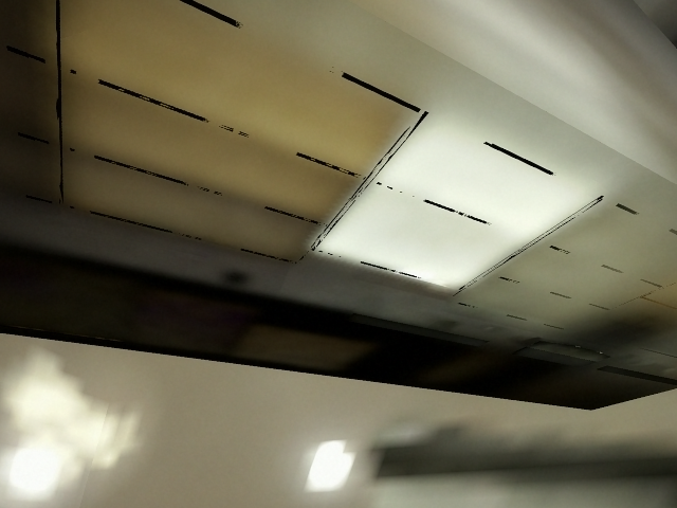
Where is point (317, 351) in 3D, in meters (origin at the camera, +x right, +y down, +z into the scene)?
(-0.137, 0.652, 2.745)

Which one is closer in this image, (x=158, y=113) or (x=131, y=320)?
(x=158, y=113)

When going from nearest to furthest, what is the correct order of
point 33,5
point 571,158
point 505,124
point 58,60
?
point 33,5 → point 58,60 → point 505,124 → point 571,158

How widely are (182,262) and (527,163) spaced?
1.423m

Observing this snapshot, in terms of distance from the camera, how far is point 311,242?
5.617 feet

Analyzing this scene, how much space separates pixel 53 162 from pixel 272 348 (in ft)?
5.594

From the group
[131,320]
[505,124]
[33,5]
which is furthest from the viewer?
[131,320]

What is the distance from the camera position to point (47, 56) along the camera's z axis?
1019mm

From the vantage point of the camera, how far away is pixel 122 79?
3.534ft

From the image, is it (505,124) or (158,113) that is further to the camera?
(505,124)

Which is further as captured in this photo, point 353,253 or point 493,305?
point 493,305

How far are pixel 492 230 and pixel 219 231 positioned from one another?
3.611ft

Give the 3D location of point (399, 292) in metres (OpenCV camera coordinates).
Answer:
(0.310, 0.197, 2.100)

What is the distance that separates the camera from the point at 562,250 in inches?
71.97

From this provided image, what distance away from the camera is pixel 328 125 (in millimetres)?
1221

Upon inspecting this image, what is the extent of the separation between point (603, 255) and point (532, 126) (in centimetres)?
96.3

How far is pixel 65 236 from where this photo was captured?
161.7cm

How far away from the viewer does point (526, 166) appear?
1.392m

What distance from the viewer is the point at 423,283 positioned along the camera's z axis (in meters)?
2.027

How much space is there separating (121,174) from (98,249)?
1.640ft

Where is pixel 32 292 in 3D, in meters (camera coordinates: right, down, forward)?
(-1.462, 0.184, 1.966)

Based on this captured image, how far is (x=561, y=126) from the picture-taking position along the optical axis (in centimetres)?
125.6

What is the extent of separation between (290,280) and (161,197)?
0.725 m
